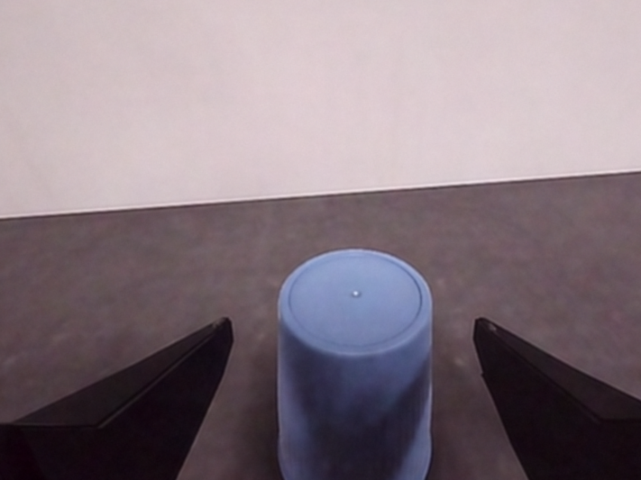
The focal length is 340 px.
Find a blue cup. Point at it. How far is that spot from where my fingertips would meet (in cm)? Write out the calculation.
Where the fingertips would meet: pixel (355, 333), depth ≈ 12.7 cm
Blue cup: pixel (350, 475), depth ≈ 13.8 cm
Forward = object depth − fingertip depth = 13.8 − 12.7 = 1.1 cm
Right of the fingertips ≈ -0.2 cm
Down from the fingertips ≈ 6.0 cm
Total distance = √(forward² + right² + down²) = √(1.1² + (-0.2)² + 6.0²) = 6.1 cm
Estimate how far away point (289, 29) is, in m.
0.36
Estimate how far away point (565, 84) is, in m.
0.45
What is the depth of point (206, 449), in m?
0.20
